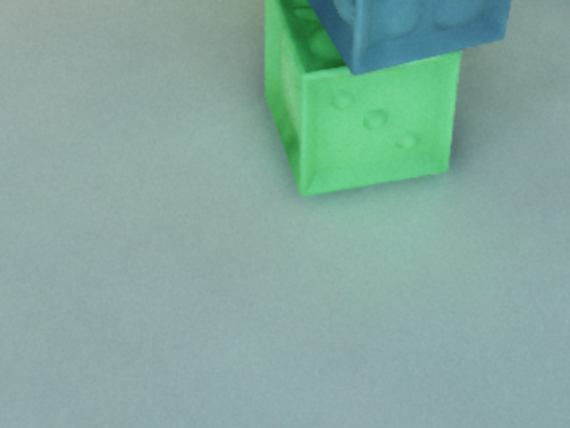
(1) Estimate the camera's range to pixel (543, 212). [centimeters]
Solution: 50.5 cm
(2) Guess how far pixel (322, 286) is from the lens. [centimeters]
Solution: 48.0 cm
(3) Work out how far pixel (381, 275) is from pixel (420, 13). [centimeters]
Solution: 8.7 cm
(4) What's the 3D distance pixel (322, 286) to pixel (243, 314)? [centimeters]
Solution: 2.9 cm
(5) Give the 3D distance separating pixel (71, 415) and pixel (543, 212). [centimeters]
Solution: 17.8 cm
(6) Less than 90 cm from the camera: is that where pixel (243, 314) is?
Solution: Yes
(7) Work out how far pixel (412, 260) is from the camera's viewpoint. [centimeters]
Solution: 48.8 cm
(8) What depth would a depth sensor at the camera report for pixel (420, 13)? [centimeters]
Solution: 46.4 cm
